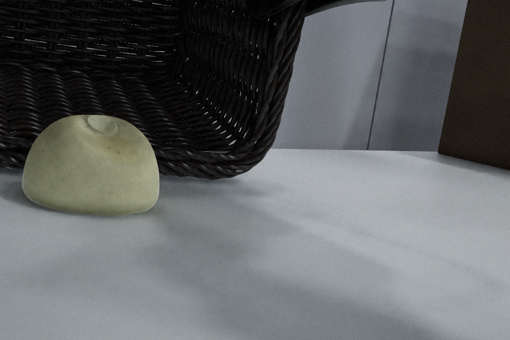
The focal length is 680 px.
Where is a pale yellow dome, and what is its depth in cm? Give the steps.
Pixel: (123, 175)
Edge pixels: (24, 165), (157, 165)
Size in pixels = 157 - 24 = 133 px
Physical size: about 6.0 cm
Distance = focal length * physical size / size in pixels = 680 * 6.0 / 133 = 30.7 cm
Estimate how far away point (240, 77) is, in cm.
42.8
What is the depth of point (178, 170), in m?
0.399
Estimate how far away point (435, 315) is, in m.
0.233
